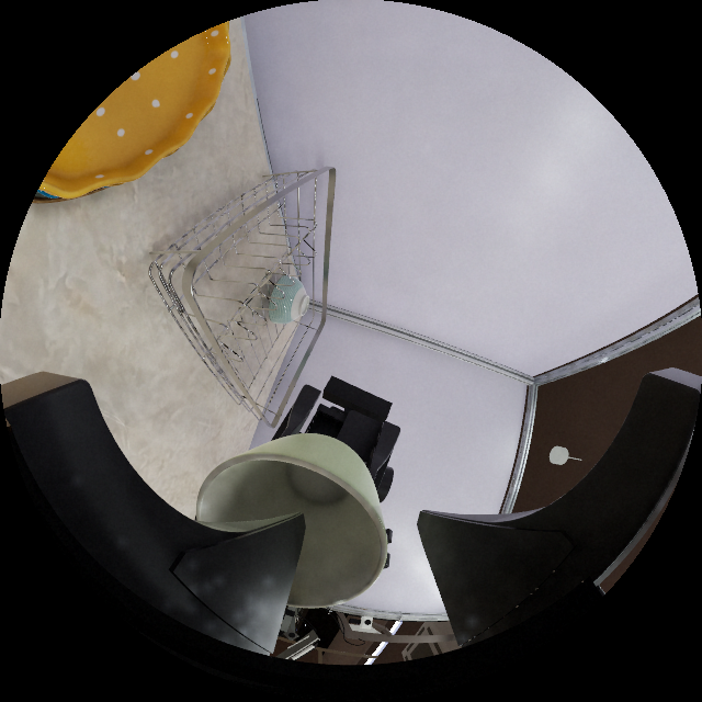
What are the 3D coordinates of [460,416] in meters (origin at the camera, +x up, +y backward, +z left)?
(-0.234, -0.788, -0.391)

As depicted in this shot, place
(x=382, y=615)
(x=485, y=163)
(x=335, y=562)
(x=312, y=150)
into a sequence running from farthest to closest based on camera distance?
(x=382, y=615), (x=312, y=150), (x=485, y=163), (x=335, y=562)

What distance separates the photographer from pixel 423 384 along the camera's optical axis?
2.697 feet

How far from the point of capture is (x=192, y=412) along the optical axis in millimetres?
342

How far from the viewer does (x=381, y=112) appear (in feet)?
0.744

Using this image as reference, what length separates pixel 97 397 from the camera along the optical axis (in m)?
0.150

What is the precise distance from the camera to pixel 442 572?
0.198ft

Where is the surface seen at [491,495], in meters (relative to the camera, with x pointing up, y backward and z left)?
(-0.541, -0.691, -0.529)

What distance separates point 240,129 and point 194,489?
2.089ft

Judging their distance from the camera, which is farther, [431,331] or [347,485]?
[431,331]

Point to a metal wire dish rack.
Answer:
(189, 286)

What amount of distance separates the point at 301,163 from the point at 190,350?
380 millimetres

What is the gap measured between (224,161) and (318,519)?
0.397 m

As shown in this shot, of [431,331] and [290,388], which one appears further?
[431,331]

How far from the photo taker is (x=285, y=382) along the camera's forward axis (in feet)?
2.661

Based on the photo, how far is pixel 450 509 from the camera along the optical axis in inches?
26.76

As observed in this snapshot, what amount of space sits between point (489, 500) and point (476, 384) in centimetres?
45.9

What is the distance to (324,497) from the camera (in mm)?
161
